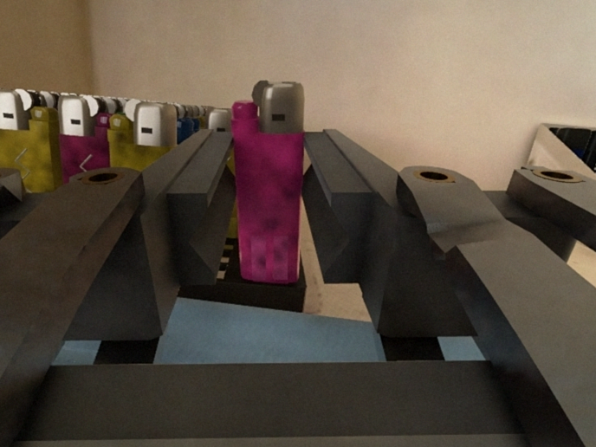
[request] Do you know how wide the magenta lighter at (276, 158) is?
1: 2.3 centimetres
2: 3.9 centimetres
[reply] 1
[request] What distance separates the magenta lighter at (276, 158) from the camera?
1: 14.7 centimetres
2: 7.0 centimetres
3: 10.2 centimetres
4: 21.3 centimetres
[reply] 3
